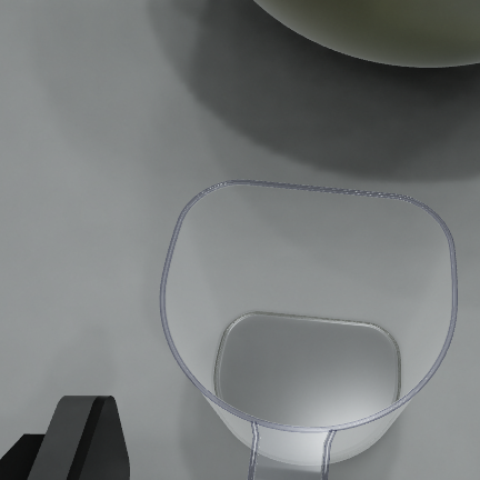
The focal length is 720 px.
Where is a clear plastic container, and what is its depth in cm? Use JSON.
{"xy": [293, 365], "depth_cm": 23.9}
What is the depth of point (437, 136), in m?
0.285
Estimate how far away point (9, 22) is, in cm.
30.6
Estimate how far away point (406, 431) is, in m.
0.234
